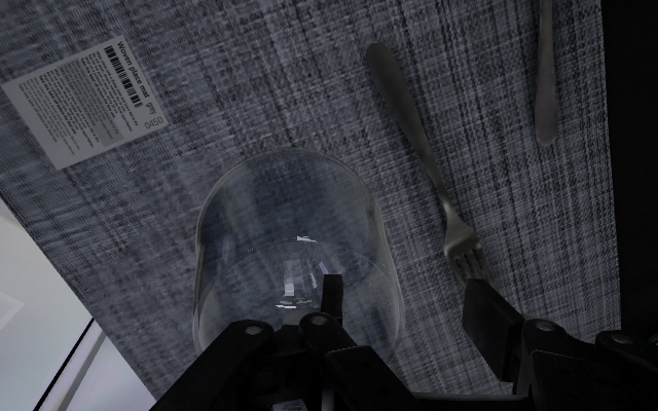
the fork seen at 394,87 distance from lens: 212 mm
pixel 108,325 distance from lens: 249 mm
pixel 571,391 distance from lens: 85 mm
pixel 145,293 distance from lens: 244 mm
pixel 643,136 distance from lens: 252 mm
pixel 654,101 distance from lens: 244 mm
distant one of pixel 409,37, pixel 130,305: Pixel 130,305
